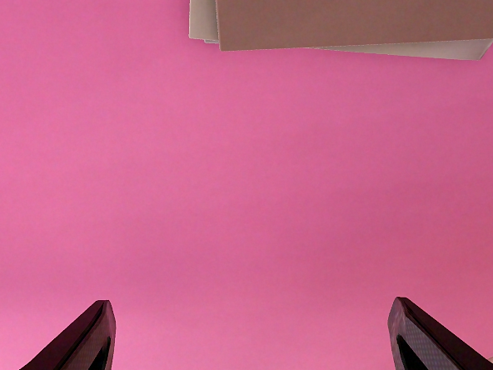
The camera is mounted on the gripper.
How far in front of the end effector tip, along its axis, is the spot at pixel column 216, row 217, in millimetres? Still 338 mm.
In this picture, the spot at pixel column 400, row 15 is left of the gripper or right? From what I can see, right.
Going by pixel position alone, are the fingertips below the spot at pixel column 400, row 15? Yes.
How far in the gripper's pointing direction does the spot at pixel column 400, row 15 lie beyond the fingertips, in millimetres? The spot at pixel column 400, row 15: 217 mm.
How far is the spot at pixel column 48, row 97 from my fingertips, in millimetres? The spot at pixel column 48, row 97 is 342 mm away.
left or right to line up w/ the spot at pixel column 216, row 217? Going by the photo, left.
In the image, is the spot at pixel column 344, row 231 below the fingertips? No.
